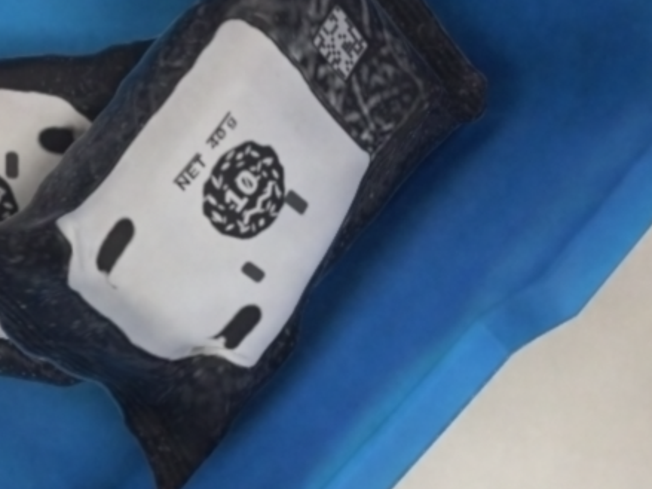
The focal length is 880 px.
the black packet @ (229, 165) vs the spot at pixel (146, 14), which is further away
That would be the spot at pixel (146, 14).

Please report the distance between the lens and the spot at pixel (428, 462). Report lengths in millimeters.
251 mm or so.

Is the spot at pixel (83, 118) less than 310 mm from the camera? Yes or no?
Yes

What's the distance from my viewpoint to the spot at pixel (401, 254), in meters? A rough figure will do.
Roughly 0.21 m.

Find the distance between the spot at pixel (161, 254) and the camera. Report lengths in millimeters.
Depth: 180 mm.

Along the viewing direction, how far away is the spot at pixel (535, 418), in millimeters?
I'd estimate 258 mm.

